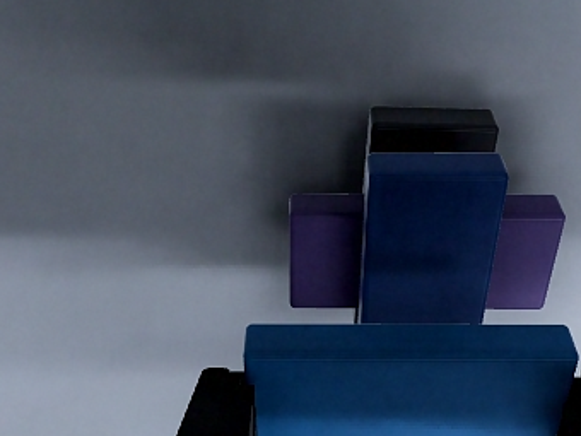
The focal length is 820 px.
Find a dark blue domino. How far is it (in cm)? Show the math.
Position in the image: (429, 204)
Edge pixels: (362, 234), (496, 241)
Size in pixels = √((496 - 362)² + (241 - 234)²) = 134 px
Actual size ≈ 2.0 cm
Distance from the camera = focal length · actual size / size in pixels = 820 · 2.0 / 134 = 12.2 cm
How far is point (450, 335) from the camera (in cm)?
10.7
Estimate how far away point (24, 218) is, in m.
0.144
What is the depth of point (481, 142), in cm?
12.6
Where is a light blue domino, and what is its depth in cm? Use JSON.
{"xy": [438, 406], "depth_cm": 10.9}
